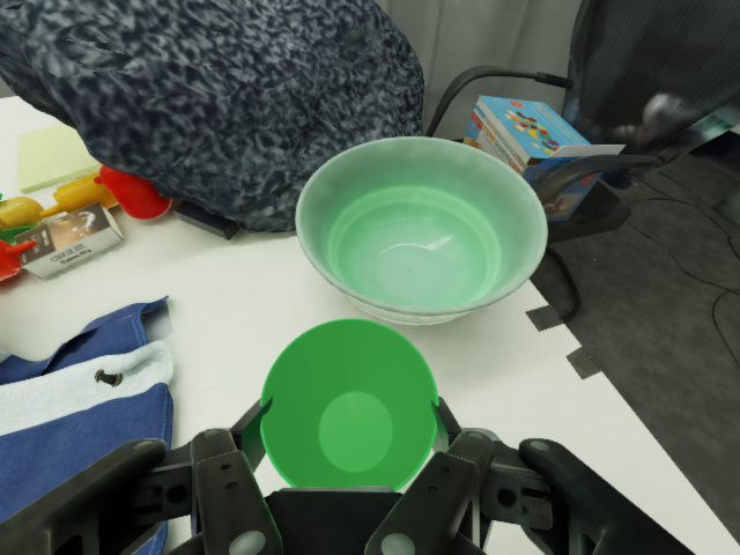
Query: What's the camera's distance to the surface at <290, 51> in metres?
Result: 0.29 m
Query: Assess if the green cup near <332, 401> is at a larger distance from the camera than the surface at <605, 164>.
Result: no
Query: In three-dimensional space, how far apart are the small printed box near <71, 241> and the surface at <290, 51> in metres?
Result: 0.27 m
